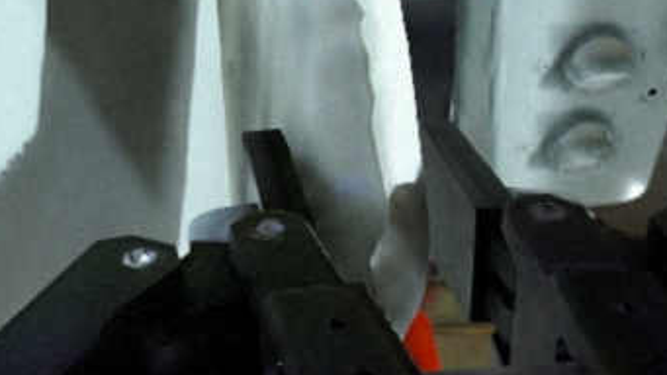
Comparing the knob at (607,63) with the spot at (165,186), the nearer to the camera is the spot at (165,186).
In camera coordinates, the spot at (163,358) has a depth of 11.9 centimeters.
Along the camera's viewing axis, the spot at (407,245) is 14.5 centimeters out.
